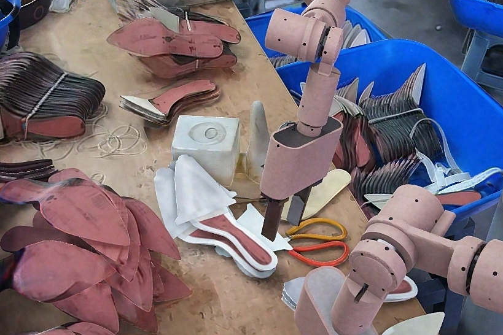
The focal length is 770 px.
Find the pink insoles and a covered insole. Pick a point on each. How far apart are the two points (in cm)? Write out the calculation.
Pink insoles: at (179, 32), depth ~ 169.1 cm
Covered insole: at (210, 214), depth ~ 137.0 cm
Offset across the image ~ 40.1 cm
Depth offset = 169.1 - 137.0 = 32.1 cm
Total distance = sqrt(offset across the image**2 + depth offset**2) = sqrt(40.1**2 + 32.1**2) = 51.4 cm
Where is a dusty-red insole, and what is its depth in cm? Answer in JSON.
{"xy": [88, 210], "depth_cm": 115.5}
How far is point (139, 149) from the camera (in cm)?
152.6
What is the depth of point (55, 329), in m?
1.045
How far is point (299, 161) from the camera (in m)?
1.158
